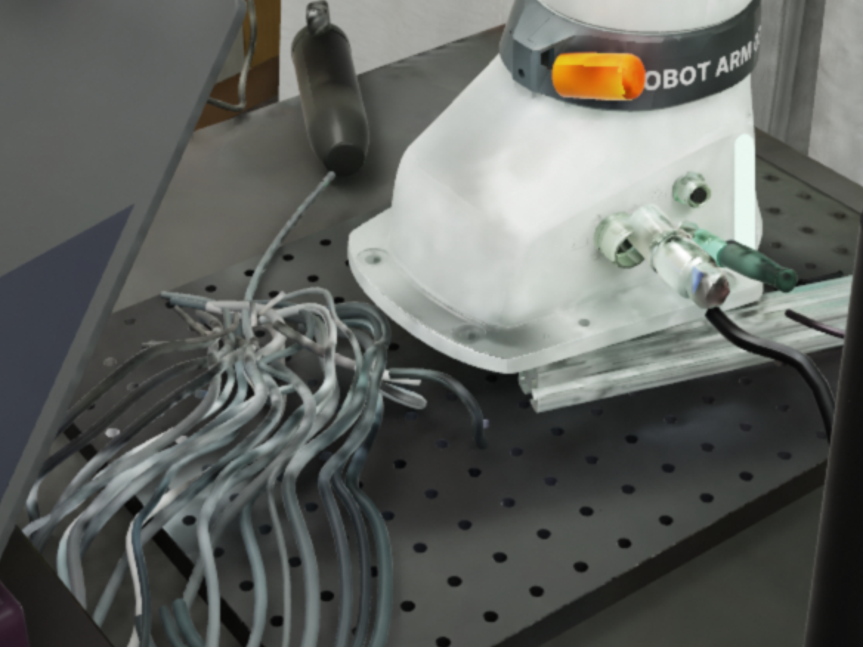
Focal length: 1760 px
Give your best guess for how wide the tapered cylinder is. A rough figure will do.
That'd be about 0.04m.

